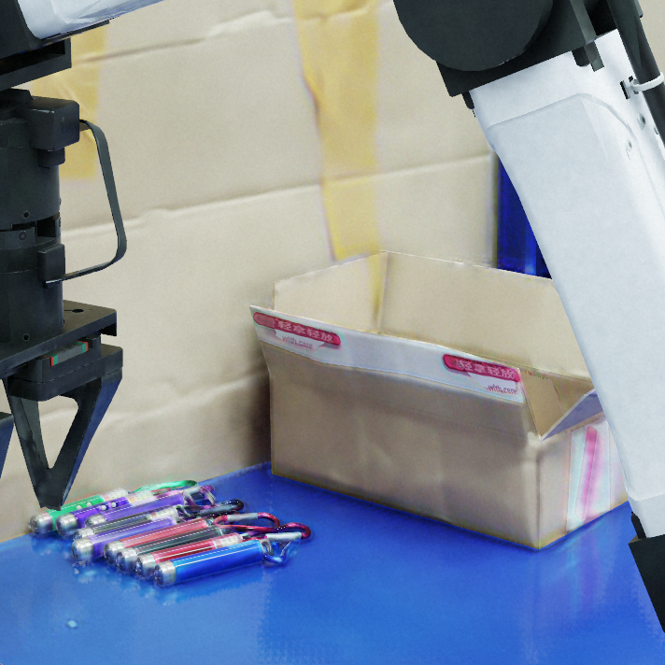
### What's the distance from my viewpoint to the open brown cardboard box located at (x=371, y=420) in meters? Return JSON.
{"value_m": 1.34}

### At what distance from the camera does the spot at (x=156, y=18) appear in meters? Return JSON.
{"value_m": 1.31}

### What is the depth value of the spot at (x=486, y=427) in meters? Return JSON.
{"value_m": 1.29}

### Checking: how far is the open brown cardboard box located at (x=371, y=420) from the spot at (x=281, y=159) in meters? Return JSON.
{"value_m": 0.18}

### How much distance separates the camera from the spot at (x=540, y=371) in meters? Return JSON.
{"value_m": 1.39}

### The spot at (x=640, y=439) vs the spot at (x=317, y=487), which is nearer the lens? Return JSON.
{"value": "spot at (x=640, y=439)"}

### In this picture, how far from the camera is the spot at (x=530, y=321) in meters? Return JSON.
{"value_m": 1.40}

